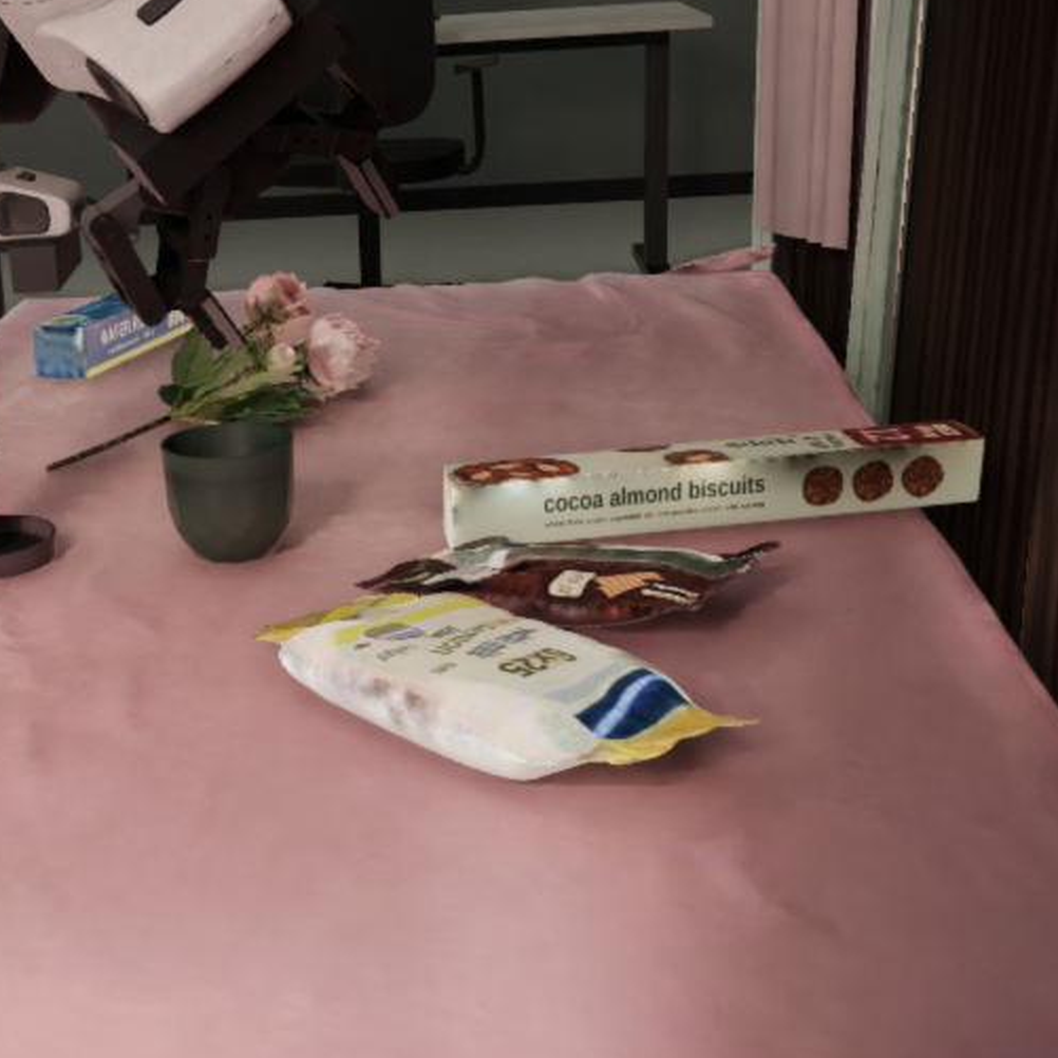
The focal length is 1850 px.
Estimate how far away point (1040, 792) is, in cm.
74.9
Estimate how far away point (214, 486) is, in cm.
104.1
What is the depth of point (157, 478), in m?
1.243
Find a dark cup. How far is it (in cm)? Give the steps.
Location: (222, 488)
Endpoints: (167, 495), (295, 490)
Apparent span = sqrt((295 - 167)^2 + (495 - 490)^2) = 128 px
Physical span: about 7.4 cm
Distance = focal length * physical span / apparent span = 1850 * 7.4 / 128 = 107.0 cm
